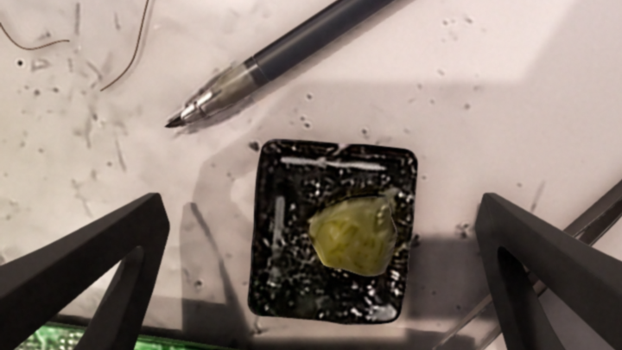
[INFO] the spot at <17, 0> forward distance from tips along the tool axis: 40 millimeters.
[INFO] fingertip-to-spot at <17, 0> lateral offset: Left by 95 millimeters.
